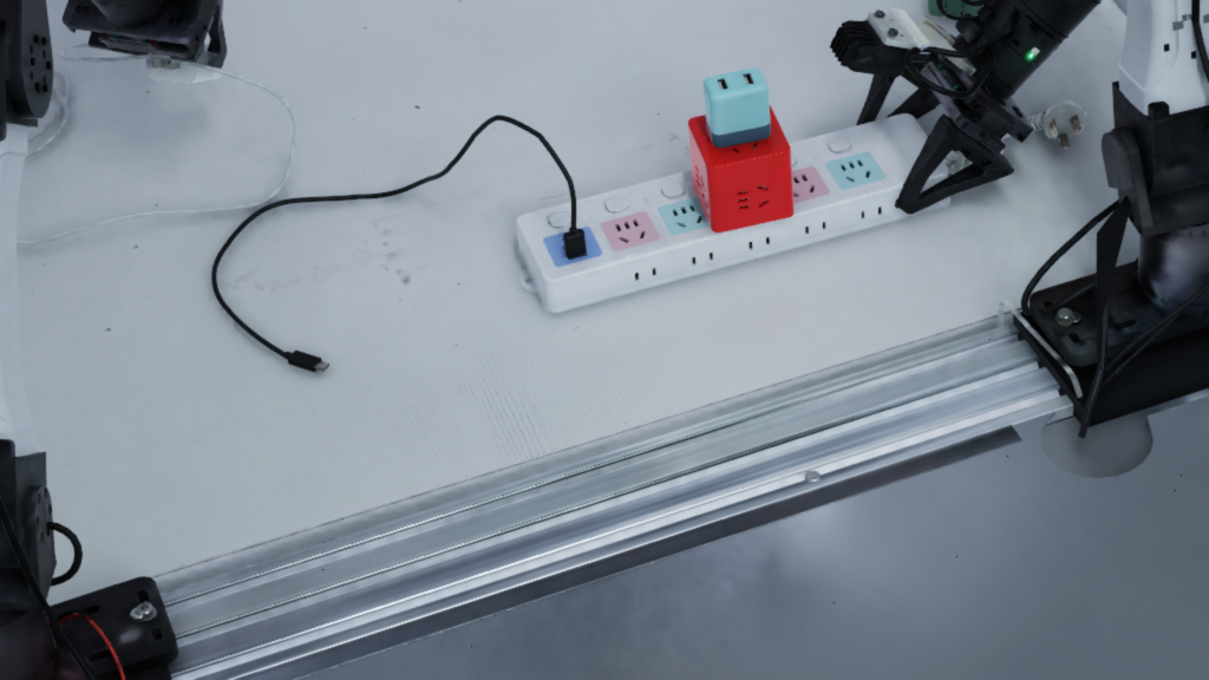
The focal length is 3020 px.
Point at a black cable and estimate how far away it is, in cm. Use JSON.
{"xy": [389, 193], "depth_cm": 220.1}
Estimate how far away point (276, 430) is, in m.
2.028
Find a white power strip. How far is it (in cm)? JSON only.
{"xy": [867, 170], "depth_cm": 213.2}
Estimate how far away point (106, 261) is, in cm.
217.8
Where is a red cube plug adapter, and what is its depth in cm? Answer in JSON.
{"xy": [743, 172], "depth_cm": 206.2}
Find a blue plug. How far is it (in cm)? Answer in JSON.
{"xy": [725, 115], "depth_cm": 204.7}
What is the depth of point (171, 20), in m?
2.106
